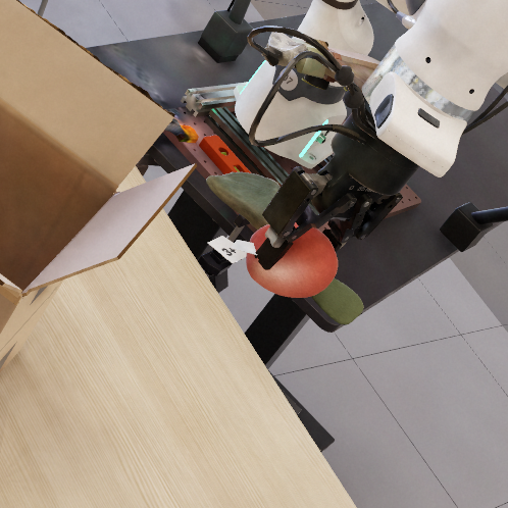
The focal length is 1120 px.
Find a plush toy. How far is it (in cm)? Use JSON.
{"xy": [300, 273], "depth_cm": 99.0}
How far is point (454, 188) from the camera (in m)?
2.170
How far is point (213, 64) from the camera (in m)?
1.968
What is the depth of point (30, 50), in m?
1.154
